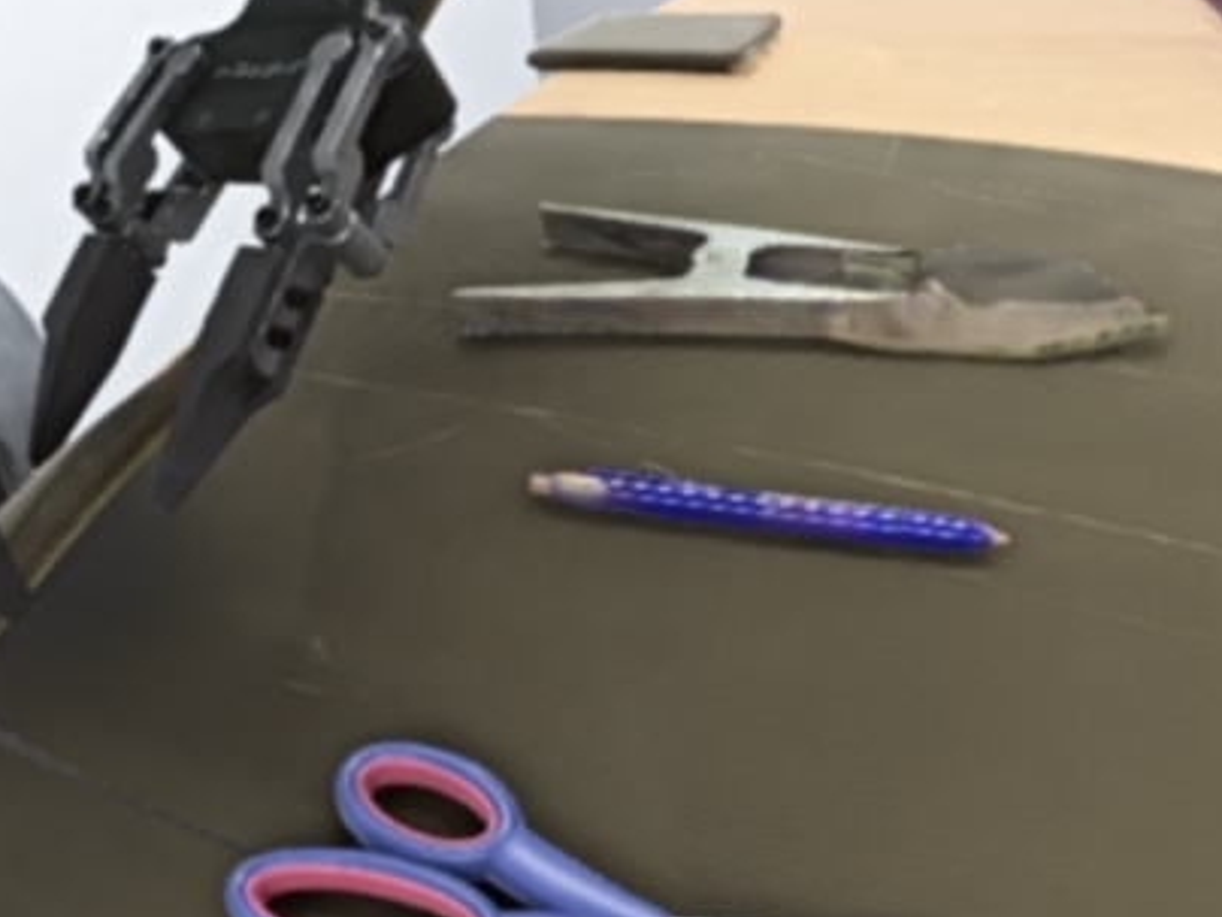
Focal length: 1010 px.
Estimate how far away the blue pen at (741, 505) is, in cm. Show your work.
True size: about 15.3 cm
Edge pixels: (532, 478), (1006, 540)
Apparent size = sqrt((1006 - 532)^2 + (540 - 478)^2) = 478 px
Distance = focal length * true size / apparent size = 1010 * 15.3 / 478 = 32.3 cm
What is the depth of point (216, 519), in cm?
33.3
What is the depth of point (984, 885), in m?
0.21
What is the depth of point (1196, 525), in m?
0.30
